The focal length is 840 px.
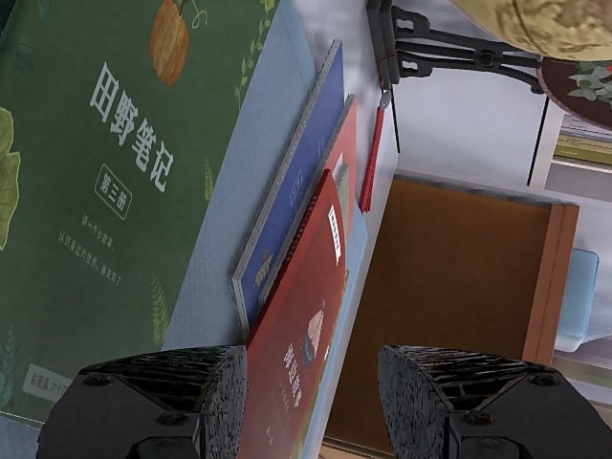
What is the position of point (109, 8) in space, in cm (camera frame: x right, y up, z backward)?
(-5.9, 6.6, -24.9)

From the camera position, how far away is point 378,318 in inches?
43.43

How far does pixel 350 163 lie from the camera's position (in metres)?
0.714

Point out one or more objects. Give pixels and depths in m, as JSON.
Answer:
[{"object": "black fan stand", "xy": [386, 36], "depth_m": 0.782}, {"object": "book", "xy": [599, 134], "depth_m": 1.002}, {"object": "red tassel", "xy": [384, 98], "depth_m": 0.843}]

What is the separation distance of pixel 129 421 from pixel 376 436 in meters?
0.953

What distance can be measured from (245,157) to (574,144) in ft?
2.206

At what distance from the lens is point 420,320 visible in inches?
43.06

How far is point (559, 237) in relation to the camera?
1.104m

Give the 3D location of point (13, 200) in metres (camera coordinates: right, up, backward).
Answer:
(-0.076, 0.008, -0.218)

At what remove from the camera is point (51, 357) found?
25.8 centimetres

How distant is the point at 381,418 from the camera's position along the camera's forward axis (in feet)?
3.459

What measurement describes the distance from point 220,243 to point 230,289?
4.6cm

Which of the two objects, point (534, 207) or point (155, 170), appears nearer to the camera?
point (155, 170)

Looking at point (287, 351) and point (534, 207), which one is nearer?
point (287, 351)

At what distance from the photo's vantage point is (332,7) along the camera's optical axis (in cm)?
63.2

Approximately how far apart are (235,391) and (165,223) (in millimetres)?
162

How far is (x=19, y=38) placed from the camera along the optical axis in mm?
203

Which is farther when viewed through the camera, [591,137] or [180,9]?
[591,137]
